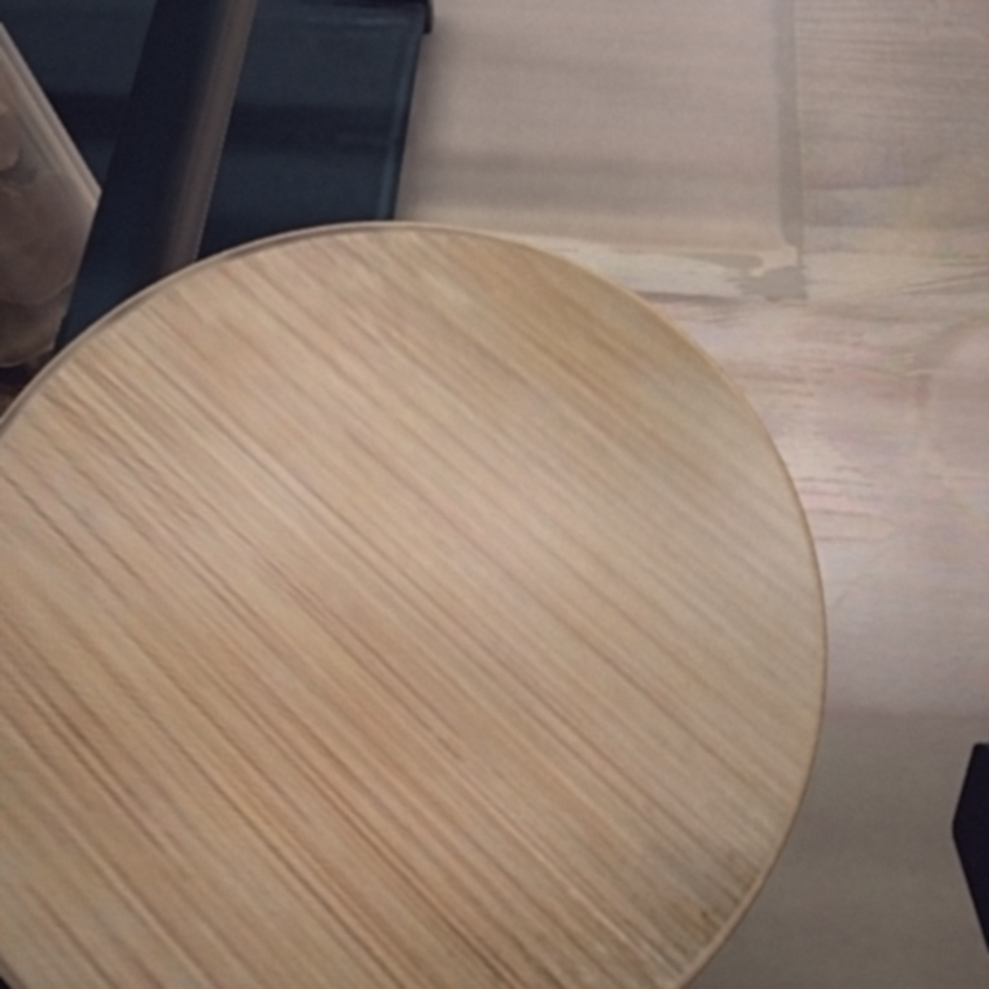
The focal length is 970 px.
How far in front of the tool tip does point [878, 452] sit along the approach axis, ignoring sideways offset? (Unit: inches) about 5.6 inches
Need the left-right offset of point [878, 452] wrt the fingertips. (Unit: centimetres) 9.3 centimetres to the right
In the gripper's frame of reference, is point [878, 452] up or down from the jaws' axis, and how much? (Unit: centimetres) 2.5 centimetres down
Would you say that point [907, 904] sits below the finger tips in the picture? yes
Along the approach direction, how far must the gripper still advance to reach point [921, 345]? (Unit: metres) about 0.166 metres
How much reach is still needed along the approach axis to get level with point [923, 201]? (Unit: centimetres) about 20.2 centimetres
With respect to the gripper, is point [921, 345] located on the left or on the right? right
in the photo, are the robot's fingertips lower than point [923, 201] yes
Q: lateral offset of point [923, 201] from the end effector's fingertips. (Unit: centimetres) 11.7 centimetres to the right
